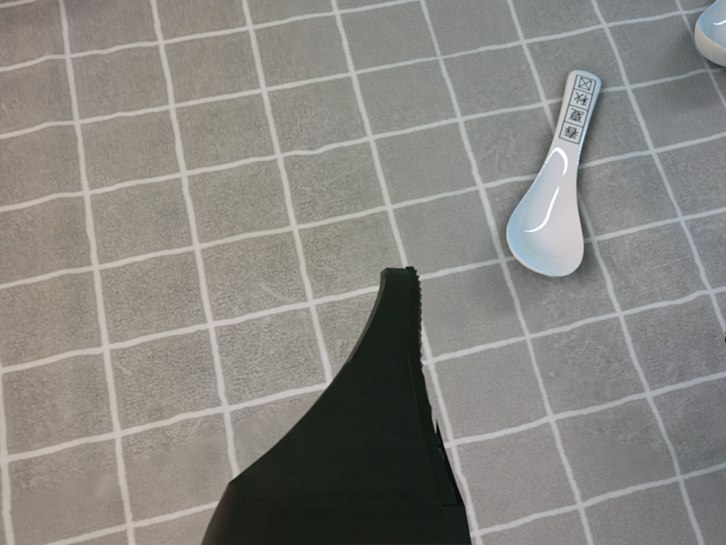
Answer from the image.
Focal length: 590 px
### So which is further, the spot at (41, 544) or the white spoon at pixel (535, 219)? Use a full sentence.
In terms of distance to the camera, between the spot at (41, 544) and the white spoon at pixel (535, 219) the larger belongs to the white spoon at pixel (535, 219).

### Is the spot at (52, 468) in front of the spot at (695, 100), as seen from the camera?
yep

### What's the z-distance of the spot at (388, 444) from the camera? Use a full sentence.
From the viewpoint of this photo, the spot at (388, 444) is 64 mm away.

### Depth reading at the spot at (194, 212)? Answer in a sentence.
The distance from the camera to the spot at (194, 212) comes out to 287 mm.

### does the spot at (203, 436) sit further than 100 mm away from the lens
yep

